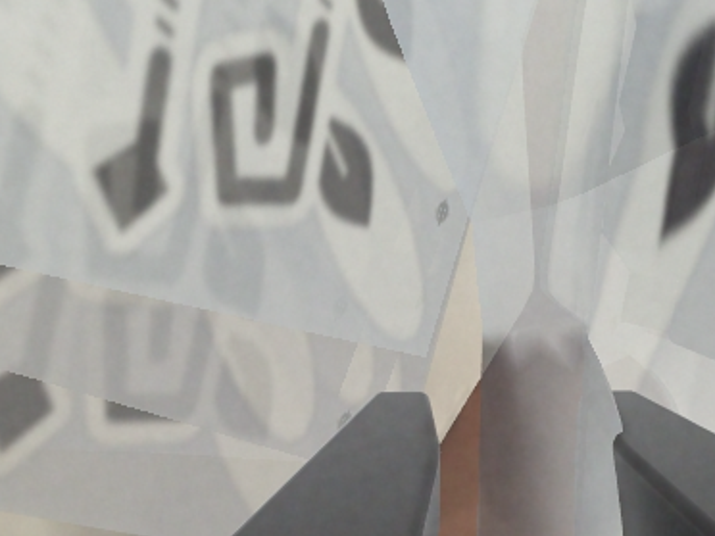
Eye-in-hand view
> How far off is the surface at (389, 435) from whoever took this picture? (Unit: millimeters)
99mm
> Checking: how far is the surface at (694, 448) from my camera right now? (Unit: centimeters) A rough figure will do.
10cm
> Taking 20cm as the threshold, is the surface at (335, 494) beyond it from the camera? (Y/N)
N
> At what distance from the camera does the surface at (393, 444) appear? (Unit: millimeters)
97mm
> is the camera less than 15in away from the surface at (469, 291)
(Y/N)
Y
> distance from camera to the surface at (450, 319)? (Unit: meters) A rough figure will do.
0.27m
